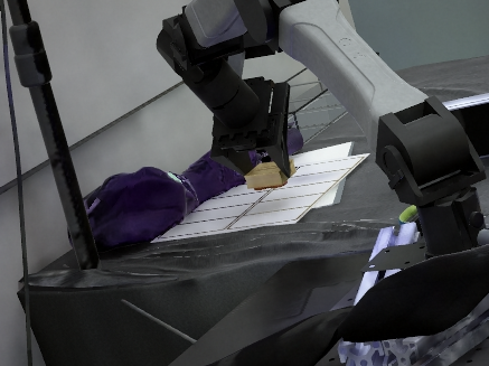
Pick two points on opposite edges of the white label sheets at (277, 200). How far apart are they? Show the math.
Real size ≈ 26.3 cm
Endpoints: (167, 240), (346, 175)
Size in pixels = √((346 - 167)² + (240 - 175)²) = 190 px
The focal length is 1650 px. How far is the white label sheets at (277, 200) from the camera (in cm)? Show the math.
Distance from the camera = focal length × real size / size in pixels = 1650 × 26.3 / 190 = 228.4 cm
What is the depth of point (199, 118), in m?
2.58
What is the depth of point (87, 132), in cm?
231.6
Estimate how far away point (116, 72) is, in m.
2.39
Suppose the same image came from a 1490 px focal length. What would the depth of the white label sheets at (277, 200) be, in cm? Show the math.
Distance from the camera = focal length × real size / size in pixels = 1490 × 26.3 / 190 = 206.2 cm
